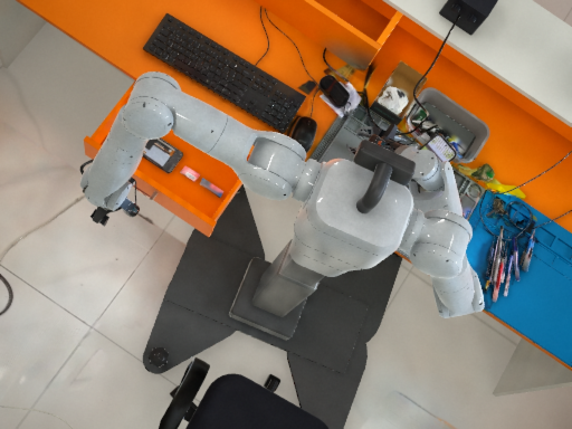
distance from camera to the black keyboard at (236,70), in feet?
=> around 7.6 ft
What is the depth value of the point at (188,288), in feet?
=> around 9.4 ft
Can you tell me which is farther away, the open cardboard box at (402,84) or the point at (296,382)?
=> the point at (296,382)
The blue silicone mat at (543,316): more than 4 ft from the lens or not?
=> yes
